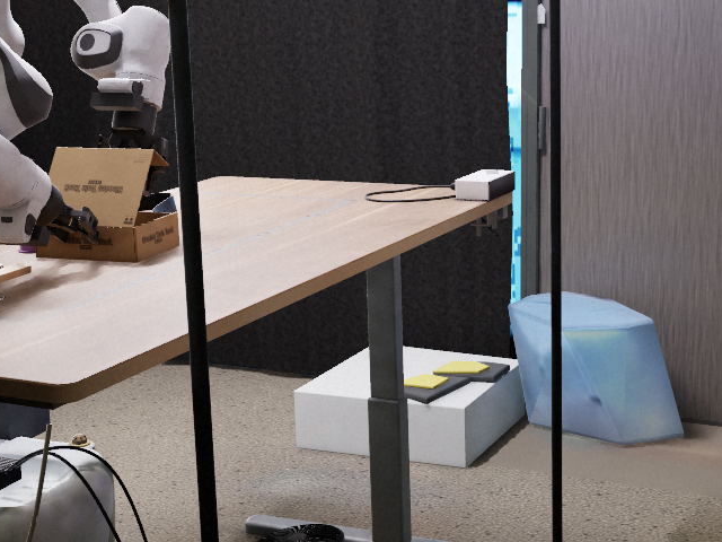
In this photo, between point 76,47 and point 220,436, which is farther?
point 220,436

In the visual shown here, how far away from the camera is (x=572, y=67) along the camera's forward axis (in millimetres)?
4057

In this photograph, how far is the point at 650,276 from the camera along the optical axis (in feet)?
13.363

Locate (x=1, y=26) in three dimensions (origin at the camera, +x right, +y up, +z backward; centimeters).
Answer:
(-73.3, 49.9, -291.2)

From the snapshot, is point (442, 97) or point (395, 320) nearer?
point (395, 320)

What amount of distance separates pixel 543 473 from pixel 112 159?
5.757 ft

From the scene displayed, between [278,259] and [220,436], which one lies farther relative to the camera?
[220,436]

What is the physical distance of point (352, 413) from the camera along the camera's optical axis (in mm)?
3902

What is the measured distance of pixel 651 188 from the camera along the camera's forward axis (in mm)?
4021

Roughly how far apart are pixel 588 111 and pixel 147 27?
185.1 centimetres

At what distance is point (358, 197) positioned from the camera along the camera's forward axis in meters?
2.935

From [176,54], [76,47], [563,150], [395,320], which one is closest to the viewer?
[176,54]

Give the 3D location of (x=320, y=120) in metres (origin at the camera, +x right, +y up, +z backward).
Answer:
(-0.124, 0.466, -4.427)

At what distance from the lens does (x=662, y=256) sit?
404.5 cm

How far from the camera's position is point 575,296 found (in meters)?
4.120

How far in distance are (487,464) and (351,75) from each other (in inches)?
50.51

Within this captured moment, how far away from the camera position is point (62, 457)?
279.5 cm

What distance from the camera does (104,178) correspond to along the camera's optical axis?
2.409m

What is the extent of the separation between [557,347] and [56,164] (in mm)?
1239

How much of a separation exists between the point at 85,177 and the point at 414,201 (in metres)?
0.716

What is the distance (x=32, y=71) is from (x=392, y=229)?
0.726 metres

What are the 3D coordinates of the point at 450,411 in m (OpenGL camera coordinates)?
(0.237, -0.371, -3.779)

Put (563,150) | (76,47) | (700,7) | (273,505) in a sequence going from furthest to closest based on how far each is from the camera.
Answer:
(563,150), (700,7), (273,505), (76,47)
